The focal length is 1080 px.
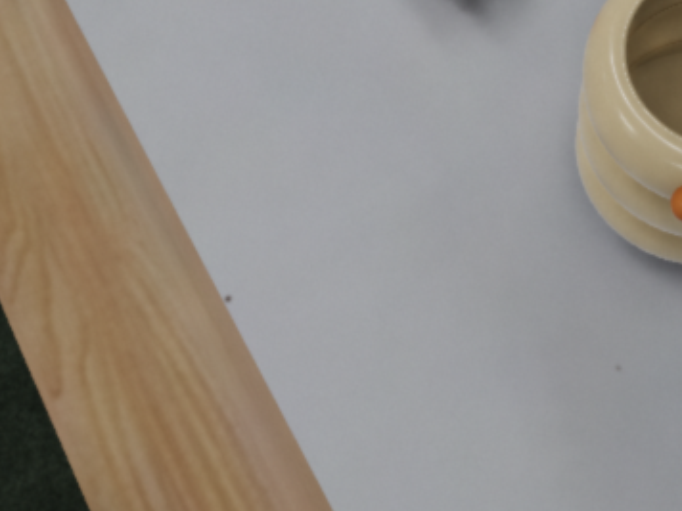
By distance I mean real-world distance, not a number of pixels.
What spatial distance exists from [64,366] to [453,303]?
194 mm

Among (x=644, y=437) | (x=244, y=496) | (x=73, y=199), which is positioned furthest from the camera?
(x=73, y=199)

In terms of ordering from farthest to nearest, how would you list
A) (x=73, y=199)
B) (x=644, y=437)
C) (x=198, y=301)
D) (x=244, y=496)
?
1. (x=73, y=199)
2. (x=198, y=301)
3. (x=244, y=496)
4. (x=644, y=437)

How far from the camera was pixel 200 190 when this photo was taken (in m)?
0.519

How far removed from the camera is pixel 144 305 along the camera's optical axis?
531mm

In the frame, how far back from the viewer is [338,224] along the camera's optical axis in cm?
49.5

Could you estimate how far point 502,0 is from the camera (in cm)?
50.6

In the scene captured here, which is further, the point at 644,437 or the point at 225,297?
the point at 225,297

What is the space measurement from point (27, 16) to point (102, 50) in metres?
0.070

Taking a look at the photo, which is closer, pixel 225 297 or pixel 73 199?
pixel 225 297

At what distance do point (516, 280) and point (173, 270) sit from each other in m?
0.171

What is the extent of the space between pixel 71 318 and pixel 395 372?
171 mm

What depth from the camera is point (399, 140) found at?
0.499 meters

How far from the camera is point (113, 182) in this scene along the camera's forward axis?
1.821ft

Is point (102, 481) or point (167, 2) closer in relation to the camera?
point (102, 481)

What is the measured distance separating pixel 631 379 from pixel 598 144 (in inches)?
4.09

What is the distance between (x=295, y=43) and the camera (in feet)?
1.735

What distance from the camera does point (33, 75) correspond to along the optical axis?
23.11 inches

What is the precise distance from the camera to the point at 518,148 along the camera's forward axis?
48.3cm

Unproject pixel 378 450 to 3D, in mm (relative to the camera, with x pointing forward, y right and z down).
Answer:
(461, 16, 83)

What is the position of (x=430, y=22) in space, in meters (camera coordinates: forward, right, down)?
(0.513, 0.043, -0.112)

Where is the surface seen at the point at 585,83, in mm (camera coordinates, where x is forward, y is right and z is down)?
(385, 89, -63)

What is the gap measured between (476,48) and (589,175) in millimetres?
101
